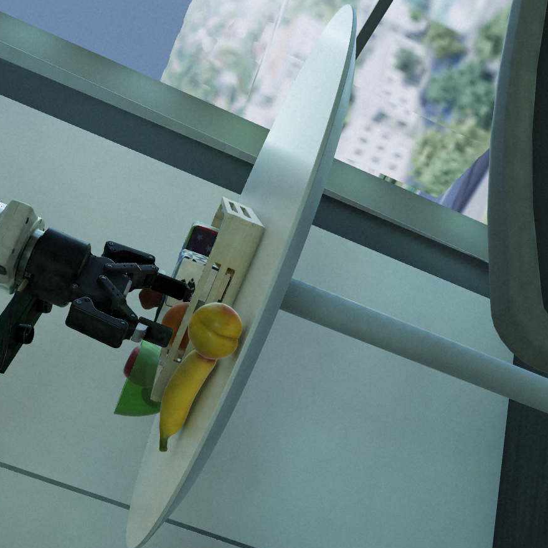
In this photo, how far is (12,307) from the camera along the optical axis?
0.665 meters

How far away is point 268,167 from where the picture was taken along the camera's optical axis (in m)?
1.234

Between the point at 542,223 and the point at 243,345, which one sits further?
the point at 243,345

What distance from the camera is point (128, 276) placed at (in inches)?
30.40

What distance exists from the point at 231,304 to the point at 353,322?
30.7cm

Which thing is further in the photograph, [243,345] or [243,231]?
[243,231]

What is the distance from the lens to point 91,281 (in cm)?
73.4

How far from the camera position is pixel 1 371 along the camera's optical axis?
723 millimetres

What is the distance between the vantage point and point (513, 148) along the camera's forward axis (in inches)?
16.10

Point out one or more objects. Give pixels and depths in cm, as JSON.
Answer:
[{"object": "yellow banana", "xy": [192, 378], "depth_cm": 89.8}, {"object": "yellow round fruit", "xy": [215, 330], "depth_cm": 74.8}, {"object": "wooden box", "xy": [226, 251], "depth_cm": 94.2}]

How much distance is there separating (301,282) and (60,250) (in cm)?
54.3

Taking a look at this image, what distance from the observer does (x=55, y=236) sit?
28.51 inches

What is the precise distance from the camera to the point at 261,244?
0.910 meters

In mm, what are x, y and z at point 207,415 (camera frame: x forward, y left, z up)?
(786, 74, -158)

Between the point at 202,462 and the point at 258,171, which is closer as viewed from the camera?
the point at 202,462

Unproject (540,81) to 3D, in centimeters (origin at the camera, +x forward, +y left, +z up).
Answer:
(46.2, -17.6, 12.7)

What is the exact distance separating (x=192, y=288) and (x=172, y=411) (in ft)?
0.639

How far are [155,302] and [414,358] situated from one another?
45.8 cm
